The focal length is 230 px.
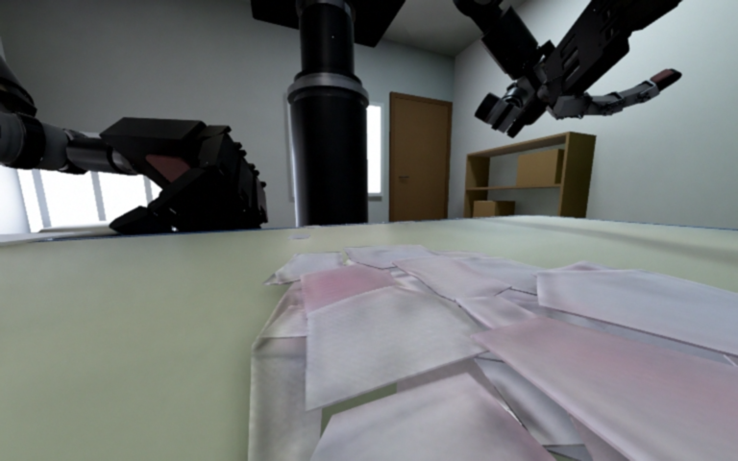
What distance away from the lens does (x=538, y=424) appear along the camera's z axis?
24mm

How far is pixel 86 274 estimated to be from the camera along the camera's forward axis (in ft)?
0.289

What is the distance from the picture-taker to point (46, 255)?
0.382 ft

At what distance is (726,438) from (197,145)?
35.1 centimetres

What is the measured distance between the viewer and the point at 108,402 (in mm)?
33

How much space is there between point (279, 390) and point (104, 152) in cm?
47.0

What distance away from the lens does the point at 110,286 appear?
0.076m

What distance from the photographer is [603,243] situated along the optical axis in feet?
0.452

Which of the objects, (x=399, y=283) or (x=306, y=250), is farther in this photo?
(x=306, y=250)

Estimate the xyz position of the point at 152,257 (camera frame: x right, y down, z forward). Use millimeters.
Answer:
(-103, 13, 111)

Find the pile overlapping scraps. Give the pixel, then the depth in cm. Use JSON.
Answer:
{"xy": [385, 343], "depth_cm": 3.2}

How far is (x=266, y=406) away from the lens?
0.027 meters

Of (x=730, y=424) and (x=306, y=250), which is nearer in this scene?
(x=730, y=424)

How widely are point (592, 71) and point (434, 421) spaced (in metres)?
0.609

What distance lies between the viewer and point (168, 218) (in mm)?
215

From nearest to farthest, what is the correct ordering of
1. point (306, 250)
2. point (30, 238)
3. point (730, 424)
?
point (730, 424) → point (306, 250) → point (30, 238)

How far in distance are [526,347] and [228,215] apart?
287 millimetres

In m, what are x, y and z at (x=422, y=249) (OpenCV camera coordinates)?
(0.020, 0.007, 0.087)
